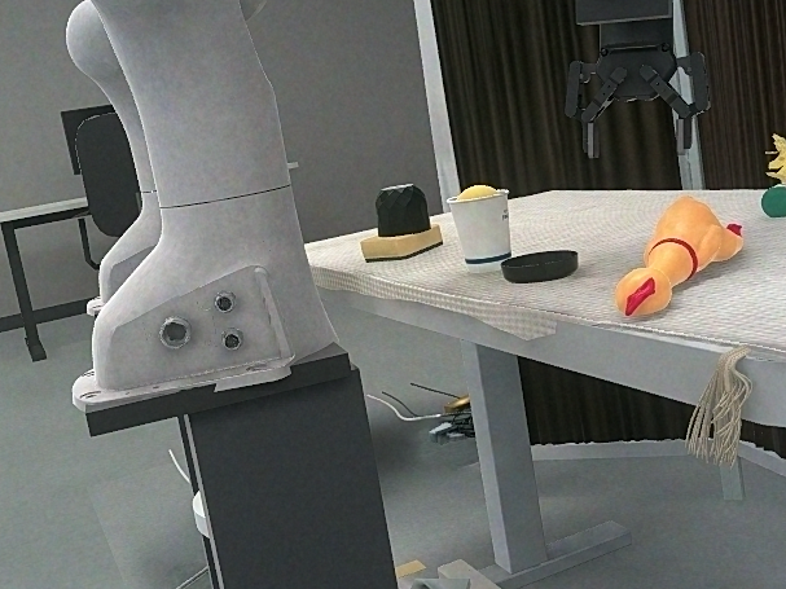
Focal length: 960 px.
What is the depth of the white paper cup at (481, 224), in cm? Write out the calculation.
Real size: about 8.6 cm
Edge pixels: (478, 198), (488, 271)
Size in pixels = sqrt((488 - 478)^2 + (271 - 198)^2) = 74 px
Depth = focal length * real size / size in pixels = 960 * 8.6 / 74 = 111.6 cm
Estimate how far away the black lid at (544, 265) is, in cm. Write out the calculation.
Real size: about 7.9 cm
Edge pixels: (502, 272), (578, 261)
Size in pixels = sqrt((578 - 502)^2 + (272 - 261)^2) = 77 px
Depth = focal length * real size / size in pixels = 960 * 7.9 / 77 = 98.5 cm
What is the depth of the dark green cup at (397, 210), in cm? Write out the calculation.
Real size: about 7.2 cm
Edge pixels: (375, 214), (427, 206)
Size in pixels = sqrt((427 - 375)^2 + (214 - 206)^2) = 53 px
Depth = focal length * real size / size in pixels = 960 * 7.2 / 53 = 130.4 cm
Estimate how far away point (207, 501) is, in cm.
75.7
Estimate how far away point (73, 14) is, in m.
1.152
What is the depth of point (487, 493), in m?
1.781
